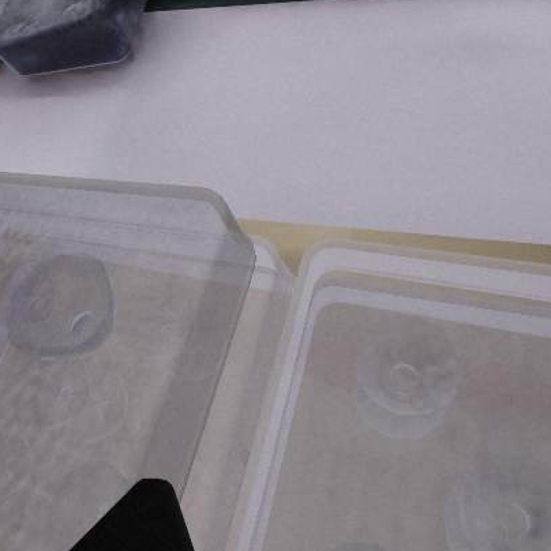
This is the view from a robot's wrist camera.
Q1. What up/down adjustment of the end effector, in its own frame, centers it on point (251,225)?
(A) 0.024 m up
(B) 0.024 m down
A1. (A) 0.024 m up

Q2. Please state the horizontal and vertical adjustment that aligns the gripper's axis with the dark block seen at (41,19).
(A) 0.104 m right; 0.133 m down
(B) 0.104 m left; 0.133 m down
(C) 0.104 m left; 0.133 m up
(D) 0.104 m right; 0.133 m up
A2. (C) 0.104 m left; 0.133 m up

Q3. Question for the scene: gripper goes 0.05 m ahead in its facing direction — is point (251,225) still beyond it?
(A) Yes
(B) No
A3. (A) Yes

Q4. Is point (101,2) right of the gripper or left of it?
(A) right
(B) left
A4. (B) left

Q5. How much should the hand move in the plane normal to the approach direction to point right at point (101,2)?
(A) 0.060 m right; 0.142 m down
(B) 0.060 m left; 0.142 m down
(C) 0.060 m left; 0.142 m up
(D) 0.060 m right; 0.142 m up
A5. (C) 0.060 m left; 0.142 m up

